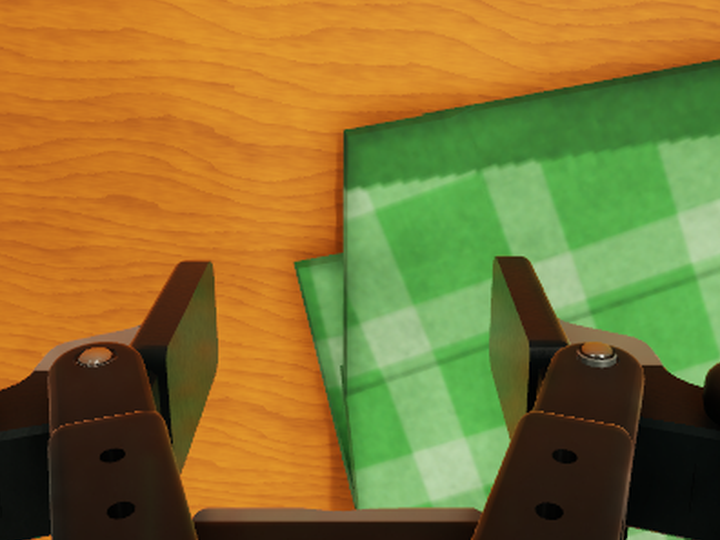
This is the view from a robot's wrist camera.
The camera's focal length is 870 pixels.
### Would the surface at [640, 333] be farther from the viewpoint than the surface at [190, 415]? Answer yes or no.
yes

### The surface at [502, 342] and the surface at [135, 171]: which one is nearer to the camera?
the surface at [502, 342]

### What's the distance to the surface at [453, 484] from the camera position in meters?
0.232m

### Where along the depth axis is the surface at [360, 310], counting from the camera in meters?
0.217m

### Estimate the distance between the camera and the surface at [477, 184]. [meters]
0.203m

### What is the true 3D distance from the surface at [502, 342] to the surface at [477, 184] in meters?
0.066m

